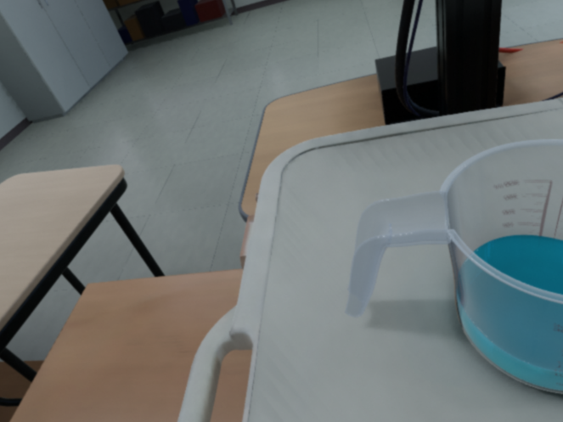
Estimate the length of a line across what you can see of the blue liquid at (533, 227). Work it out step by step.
Real size ≈ 11.2 cm
Edges: (508, 376), (548, 139)
Size in the image = sqrt((548 - 508)^2 + (376 - 139)^2) = 240 px
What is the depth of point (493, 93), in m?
0.515
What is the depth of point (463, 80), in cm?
50.9
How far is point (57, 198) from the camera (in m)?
0.989
